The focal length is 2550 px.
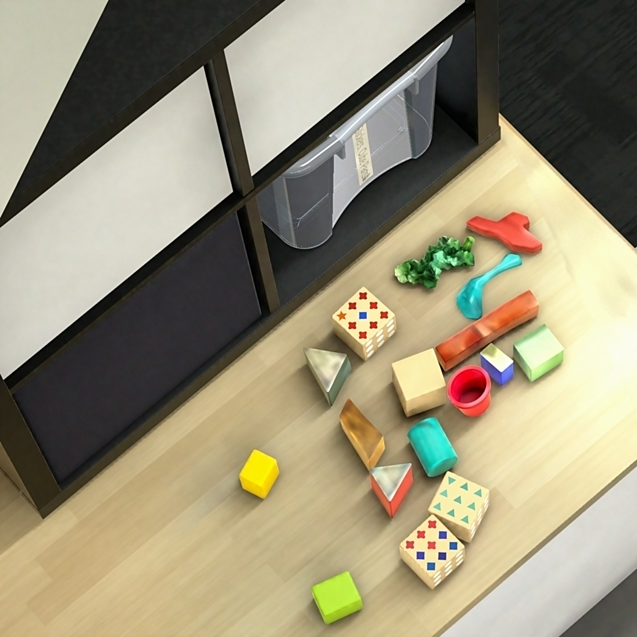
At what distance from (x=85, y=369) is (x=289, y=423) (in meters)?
0.354

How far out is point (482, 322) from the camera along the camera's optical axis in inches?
125.17

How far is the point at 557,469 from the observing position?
313.7 centimetres

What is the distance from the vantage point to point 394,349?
3.210 meters

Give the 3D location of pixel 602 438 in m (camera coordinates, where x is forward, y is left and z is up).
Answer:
(3.148, -0.350, -0.148)

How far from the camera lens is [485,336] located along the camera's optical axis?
10.416 ft

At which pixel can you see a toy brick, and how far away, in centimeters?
(344, 590), 305.5 centimeters

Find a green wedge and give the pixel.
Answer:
[331,364]

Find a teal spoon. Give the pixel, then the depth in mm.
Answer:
[474,295], 3219 mm

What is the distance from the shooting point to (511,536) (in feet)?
10.202

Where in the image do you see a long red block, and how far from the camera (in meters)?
[455,352], 3.164 meters

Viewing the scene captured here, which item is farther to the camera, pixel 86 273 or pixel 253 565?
pixel 253 565

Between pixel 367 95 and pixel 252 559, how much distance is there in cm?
60.6

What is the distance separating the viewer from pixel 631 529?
3.591 metres

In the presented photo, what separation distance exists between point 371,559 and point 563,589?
54.5cm

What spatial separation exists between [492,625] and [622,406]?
424 mm

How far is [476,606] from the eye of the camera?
326.6 cm

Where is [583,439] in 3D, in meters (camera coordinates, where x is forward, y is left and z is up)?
(3.149, -0.327, -0.149)

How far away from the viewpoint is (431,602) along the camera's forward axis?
3.086 m

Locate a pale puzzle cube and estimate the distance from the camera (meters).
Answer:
(461, 495), 3.073 meters

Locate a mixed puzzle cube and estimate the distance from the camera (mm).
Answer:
[361, 317], 3167 mm

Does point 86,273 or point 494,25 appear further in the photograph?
point 494,25

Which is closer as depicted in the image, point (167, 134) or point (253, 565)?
point (167, 134)
